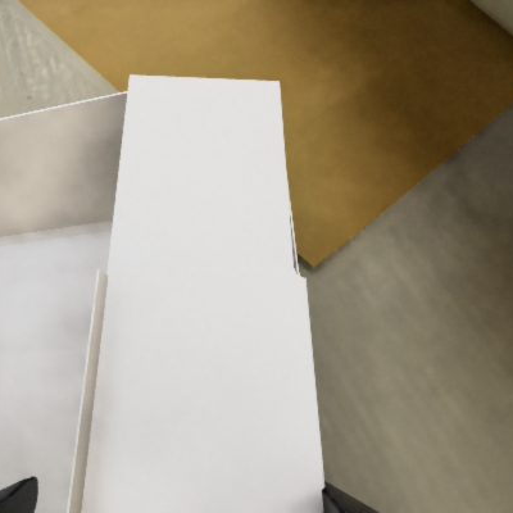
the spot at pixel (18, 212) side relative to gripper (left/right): left
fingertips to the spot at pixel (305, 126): 15.1 centimetres
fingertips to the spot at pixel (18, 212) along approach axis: 9.8 centimetres
